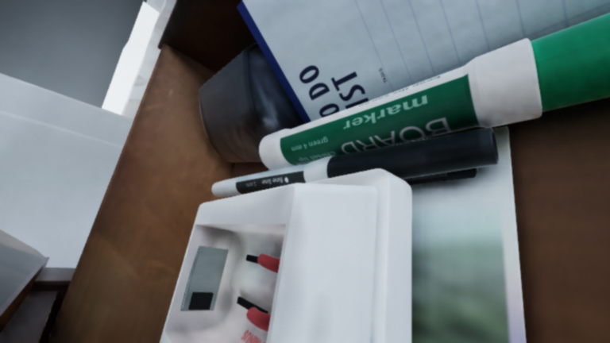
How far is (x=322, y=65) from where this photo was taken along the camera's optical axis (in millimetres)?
97

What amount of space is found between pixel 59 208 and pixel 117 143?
12.33 inches

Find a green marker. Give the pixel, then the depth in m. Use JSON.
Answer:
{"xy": [499, 93], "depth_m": 0.053}

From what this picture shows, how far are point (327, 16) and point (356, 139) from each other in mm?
45

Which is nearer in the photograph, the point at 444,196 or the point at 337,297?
the point at 337,297

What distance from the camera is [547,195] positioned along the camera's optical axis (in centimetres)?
5.5

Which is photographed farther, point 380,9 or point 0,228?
point 0,228

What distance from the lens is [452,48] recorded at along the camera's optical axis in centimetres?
6.9

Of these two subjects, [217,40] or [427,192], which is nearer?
[427,192]

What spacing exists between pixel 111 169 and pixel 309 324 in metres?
1.283

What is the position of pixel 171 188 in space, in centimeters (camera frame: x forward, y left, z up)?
(16.6, 9.1, -1.2)

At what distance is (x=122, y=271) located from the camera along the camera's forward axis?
0.144 meters

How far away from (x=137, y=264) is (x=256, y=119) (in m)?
0.120

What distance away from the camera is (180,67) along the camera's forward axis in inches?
6.97

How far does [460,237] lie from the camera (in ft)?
0.202

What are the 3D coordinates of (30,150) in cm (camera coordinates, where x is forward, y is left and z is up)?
(87.9, 99.6, 7.6)

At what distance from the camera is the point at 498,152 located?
6.2 centimetres

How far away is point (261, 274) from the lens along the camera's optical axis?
75mm
